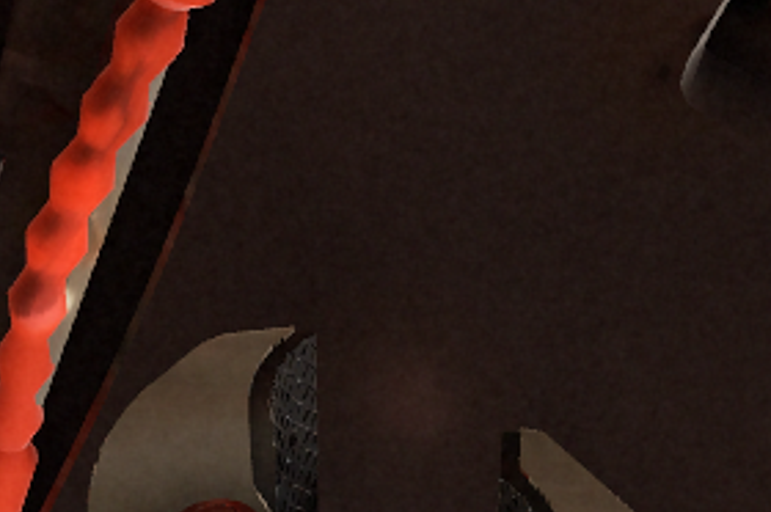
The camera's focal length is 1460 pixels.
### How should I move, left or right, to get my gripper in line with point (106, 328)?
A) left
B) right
A

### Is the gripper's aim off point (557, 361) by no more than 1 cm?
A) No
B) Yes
A

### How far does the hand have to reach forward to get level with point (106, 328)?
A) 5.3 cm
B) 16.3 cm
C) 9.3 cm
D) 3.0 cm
A

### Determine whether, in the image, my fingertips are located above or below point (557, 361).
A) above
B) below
B

